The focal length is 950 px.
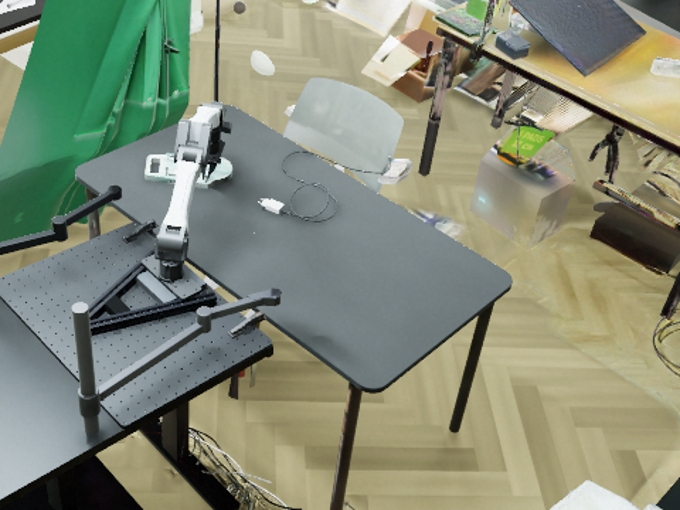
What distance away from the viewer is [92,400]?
2.180m

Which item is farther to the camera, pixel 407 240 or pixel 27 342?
pixel 407 240

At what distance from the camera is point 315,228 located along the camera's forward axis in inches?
117.19

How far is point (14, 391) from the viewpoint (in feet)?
7.688

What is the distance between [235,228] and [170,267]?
39.0cm

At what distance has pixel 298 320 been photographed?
8.692ft

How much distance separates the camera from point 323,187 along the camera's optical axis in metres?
3.151

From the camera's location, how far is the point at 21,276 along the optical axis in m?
2.644

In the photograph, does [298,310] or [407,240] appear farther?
[407,240]

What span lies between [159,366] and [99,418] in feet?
0.689

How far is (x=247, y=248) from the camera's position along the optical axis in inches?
112.91

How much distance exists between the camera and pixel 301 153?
129.61 inches

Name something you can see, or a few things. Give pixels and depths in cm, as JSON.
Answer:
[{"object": "chair", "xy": [374, 133], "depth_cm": 351.0}]

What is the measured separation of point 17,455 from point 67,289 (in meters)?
0.560

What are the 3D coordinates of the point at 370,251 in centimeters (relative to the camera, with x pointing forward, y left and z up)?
(291.8, -9.4, 1.1)

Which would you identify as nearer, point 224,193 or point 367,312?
point 367,312

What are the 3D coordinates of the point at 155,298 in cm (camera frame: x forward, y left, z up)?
(261.8, 50.9, -11.9)

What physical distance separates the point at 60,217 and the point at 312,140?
1.310 m
